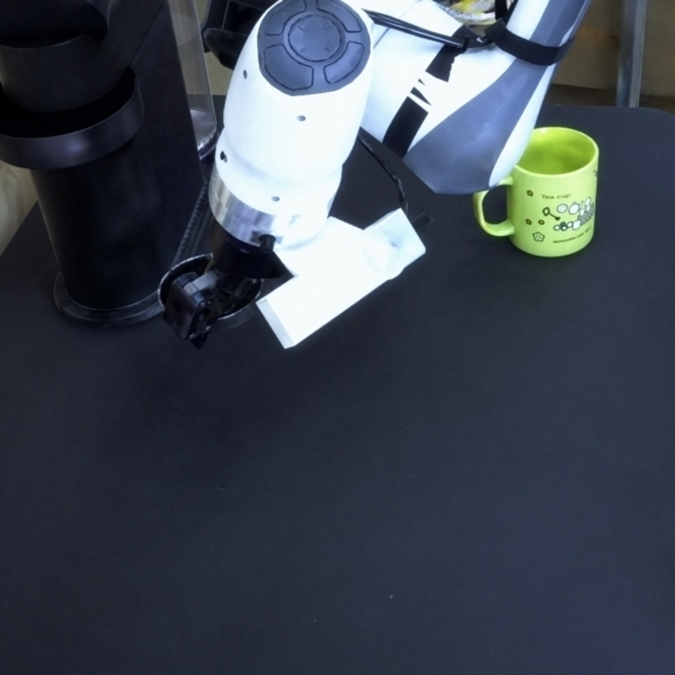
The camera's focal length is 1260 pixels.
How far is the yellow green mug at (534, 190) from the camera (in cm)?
122.0
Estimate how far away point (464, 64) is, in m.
0.814
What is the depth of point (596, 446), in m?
1.032
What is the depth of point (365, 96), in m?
0.784
